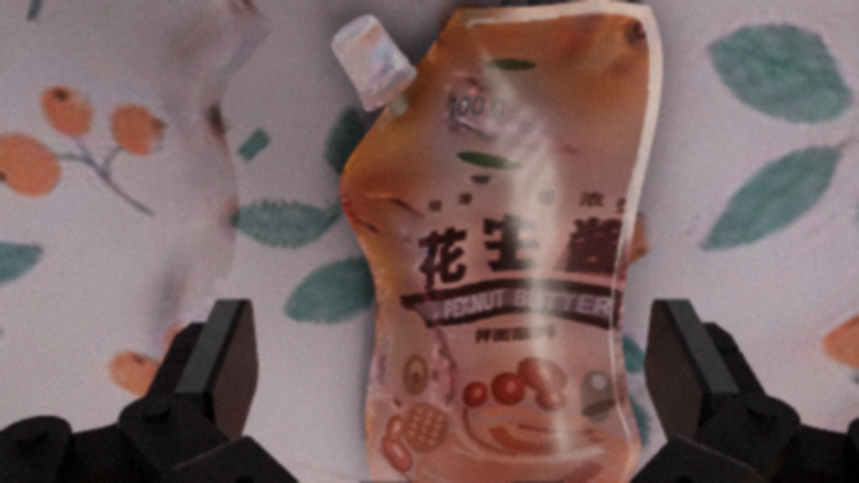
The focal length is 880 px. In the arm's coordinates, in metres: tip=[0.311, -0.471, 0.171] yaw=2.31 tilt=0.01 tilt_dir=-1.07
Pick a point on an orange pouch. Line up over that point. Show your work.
Orange pouch: at (482, 250)
Spot straight below the gripper: (448, 194)
Error right in the picture: about 0.011 m
Error up in the picture: about -0.018 m
Picture right, in the arm's axes = (cos(yaw), sin(yaw)) = (cos(2.31), sin(2.31)) = (-0.674, 0.739)
Picture up, in the arm's axes = (-sin(yaw), cos(yaw)) = (-0.739, -0.674)
Move = error right * picture right + error up * picture up = 0.011 * (-0.674, 0.739) + (-0.018) * (-0.739, -0.674) = (0.006, 0.020) m
Target = tip + move = (0.311, -0.471) + (0.006, 0.020) = (0.317, -0.451) m
Distance to move = sqrt(0.006^2 + 0.020^2) = 0.021 m
Lined up before moving (within 0.02 m)? 0.021 >= 0.02, so no
